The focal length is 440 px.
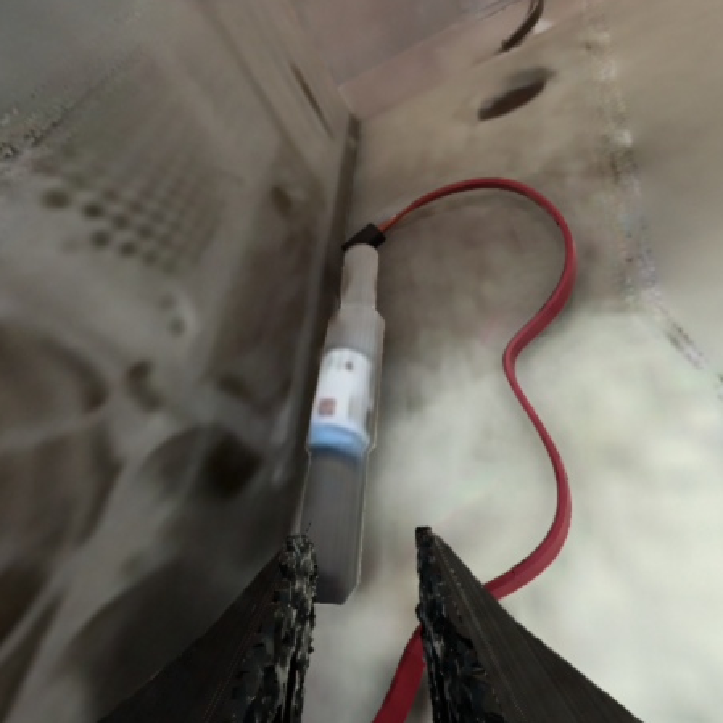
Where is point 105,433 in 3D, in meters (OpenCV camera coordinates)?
(-0.058, 0.016, 0.101)

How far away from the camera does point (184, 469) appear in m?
0.12

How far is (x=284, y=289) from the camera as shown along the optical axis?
0.612 feet

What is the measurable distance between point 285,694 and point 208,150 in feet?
0.56

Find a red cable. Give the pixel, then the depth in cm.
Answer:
[508, 586], 10.8 cm

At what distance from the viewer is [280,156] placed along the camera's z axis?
0.22 m

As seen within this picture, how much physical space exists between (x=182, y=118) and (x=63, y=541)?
141 millimetres

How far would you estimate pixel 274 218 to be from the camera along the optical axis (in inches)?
7.71

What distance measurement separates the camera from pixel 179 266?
0.14 m

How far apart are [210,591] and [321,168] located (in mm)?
222

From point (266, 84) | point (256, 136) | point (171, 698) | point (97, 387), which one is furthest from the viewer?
point (266, 84)

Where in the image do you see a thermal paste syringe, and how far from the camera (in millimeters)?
(356, 379), 161 millimeters

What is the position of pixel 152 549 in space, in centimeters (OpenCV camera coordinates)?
(-4.8, 4.4, 10.3)

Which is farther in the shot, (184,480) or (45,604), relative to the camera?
(184,480)

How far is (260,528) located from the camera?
0.14 metres

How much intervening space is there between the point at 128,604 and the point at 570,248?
160 mm

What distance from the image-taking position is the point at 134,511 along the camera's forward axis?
10.2cm

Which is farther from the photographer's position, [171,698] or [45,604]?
[45,604]

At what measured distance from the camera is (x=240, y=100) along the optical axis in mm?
199
